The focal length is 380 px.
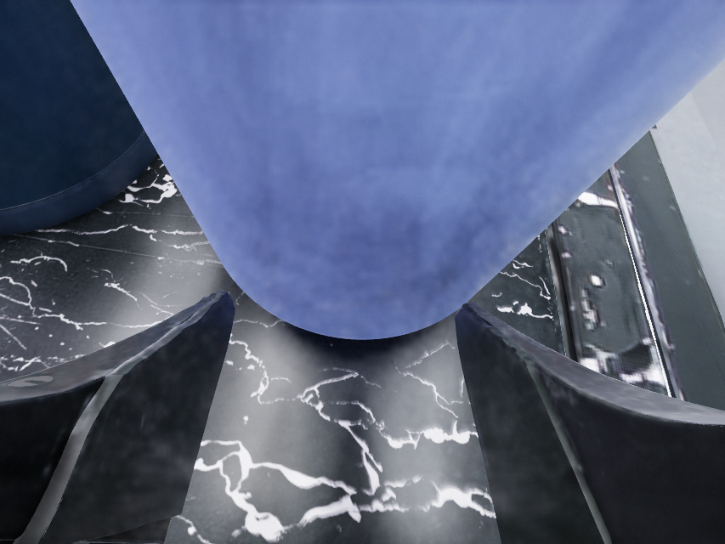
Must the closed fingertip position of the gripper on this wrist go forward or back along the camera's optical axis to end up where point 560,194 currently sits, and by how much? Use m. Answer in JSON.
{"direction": "back", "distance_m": 0.019}

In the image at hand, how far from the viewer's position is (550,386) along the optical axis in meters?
0.088

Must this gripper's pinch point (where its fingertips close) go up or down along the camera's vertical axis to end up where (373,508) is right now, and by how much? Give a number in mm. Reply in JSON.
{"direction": "down", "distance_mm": 126}

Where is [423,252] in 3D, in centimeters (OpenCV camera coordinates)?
(2.0, -0.6, 13.0)

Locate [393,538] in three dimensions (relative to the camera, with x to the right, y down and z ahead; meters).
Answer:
(0.017, 0.147, 0.213)

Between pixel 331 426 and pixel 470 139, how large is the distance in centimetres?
20.2

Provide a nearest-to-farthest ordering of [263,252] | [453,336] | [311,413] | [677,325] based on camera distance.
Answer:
[263,252], [311,413], [453,336], [677,325]

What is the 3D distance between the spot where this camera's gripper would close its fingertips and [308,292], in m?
0.035

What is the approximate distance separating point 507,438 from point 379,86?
0.308 ft

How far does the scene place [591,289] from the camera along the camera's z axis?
0.313 meters

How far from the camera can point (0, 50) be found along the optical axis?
19.4cm

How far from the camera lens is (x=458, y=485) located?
0.753 feet

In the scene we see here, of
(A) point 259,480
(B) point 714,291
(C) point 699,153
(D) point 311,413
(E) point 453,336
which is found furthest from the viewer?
(C) point 699,153

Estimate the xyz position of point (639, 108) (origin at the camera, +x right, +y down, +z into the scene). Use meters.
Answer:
(0.063, -0.037, 0.090)

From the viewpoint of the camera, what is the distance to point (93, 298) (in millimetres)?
260

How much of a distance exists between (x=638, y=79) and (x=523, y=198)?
38 millimetres

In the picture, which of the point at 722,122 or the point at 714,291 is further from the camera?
the point at 722,122

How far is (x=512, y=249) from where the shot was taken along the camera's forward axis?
0.156 meters

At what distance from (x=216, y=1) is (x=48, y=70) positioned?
0.230 m

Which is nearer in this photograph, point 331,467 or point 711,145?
point 331,467

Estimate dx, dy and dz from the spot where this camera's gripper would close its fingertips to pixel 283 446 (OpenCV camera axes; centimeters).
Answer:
(-4.1, 9.6, 9.0)

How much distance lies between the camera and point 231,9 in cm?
6.5

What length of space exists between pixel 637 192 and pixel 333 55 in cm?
40.2

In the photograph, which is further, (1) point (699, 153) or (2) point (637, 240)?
(1) point (699, 153)

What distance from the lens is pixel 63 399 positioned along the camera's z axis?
64mm

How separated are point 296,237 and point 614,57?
3.66 inches

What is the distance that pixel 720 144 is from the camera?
421 millimetres
